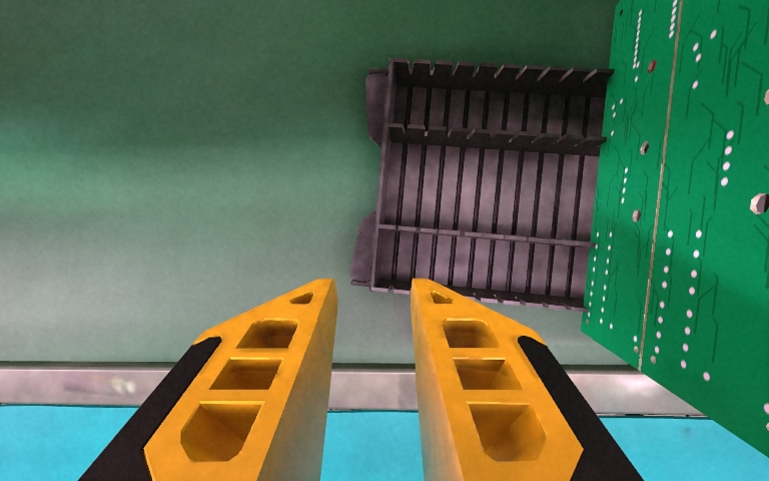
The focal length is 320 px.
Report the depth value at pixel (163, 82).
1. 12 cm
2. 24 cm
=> 2
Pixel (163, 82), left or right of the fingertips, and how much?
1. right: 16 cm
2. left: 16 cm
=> 2
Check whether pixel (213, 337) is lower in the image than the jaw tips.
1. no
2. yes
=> 2
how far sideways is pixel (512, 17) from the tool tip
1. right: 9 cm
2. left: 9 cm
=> 1
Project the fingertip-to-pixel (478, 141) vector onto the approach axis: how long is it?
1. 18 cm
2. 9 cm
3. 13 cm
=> 3
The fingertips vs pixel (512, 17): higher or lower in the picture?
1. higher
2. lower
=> 2
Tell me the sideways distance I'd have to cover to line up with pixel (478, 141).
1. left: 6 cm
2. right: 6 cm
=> 2
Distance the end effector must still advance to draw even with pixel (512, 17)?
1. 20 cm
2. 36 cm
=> 1
